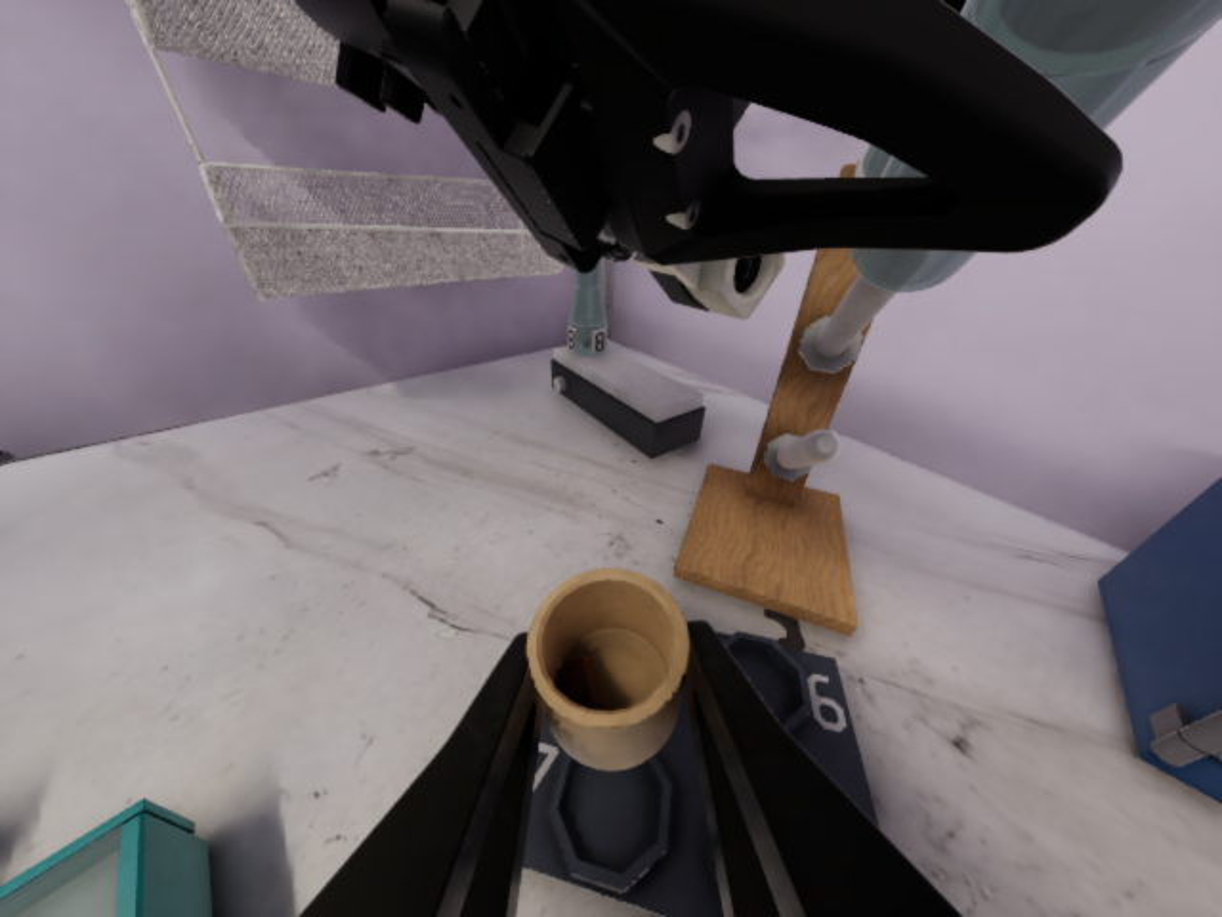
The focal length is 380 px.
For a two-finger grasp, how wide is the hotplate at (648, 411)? 8.4 cm.
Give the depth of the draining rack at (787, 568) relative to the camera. 25.4 cm.
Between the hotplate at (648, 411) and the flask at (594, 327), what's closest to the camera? The hotplate.
